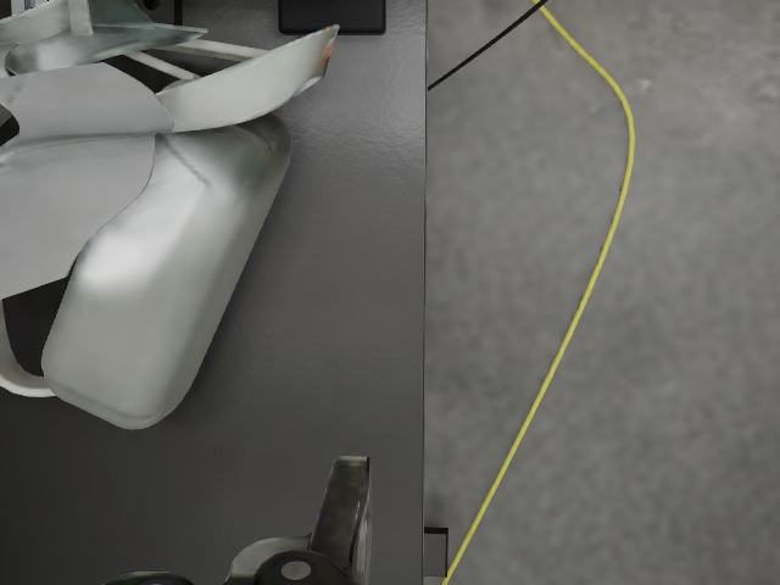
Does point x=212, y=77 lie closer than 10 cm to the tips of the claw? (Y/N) N
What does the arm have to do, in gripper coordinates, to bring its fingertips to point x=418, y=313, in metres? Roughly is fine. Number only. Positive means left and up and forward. [0.04, -0.04, 0.28]
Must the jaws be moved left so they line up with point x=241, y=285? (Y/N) Y
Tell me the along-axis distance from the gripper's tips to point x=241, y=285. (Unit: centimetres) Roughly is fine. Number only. 29
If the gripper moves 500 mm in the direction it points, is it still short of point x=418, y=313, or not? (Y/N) N
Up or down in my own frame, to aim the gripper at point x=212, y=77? up
